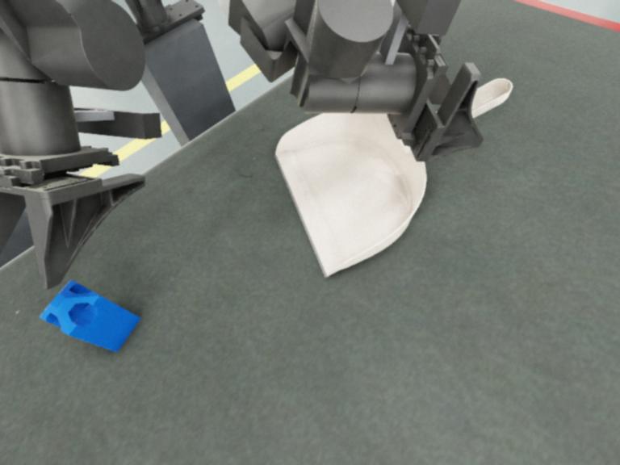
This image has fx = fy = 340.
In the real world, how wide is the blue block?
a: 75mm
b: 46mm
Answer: b
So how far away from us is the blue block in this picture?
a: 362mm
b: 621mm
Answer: a
